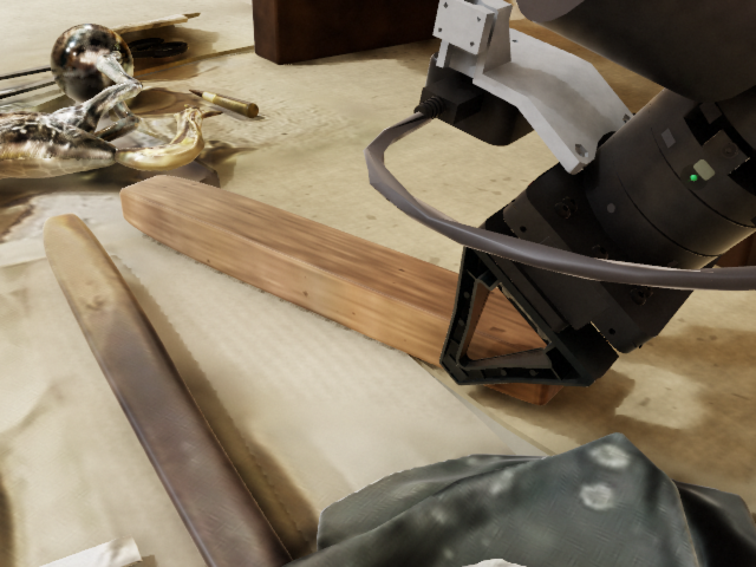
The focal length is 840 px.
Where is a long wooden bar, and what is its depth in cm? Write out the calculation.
Location: (124, 324)
Edges: (125, 416), (184, 381)
Size in the image = √((184 − 125)² + (416 − 381)²) = 69 px
True size ≈ 2.7 cm
Depth = focal length × true size ÷ size in the image = 840 × 2.7 ÷ 69 = 32.9 cm
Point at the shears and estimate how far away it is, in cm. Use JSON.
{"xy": [141, 52], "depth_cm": 78.3}
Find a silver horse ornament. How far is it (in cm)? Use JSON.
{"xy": [64, 139], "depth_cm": 54.0}
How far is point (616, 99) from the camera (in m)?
0.33
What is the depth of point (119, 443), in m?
0.33
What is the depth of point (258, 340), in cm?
39.8
